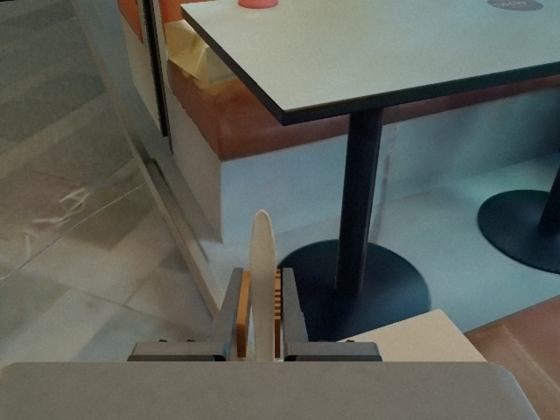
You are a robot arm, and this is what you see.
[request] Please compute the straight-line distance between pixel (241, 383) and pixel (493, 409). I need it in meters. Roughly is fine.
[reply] about 0.06 meters
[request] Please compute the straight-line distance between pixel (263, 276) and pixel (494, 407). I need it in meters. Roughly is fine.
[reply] about 0.11 meters
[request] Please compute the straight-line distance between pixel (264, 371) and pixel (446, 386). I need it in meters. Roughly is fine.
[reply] about 0.04 meters
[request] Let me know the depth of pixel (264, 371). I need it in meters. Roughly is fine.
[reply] about 0.13 meters
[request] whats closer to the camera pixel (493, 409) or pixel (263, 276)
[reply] pixel (493, 409)
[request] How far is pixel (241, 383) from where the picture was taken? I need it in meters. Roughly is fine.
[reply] about 0.13 meters
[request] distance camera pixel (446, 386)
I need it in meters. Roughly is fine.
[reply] about 0.13 meters
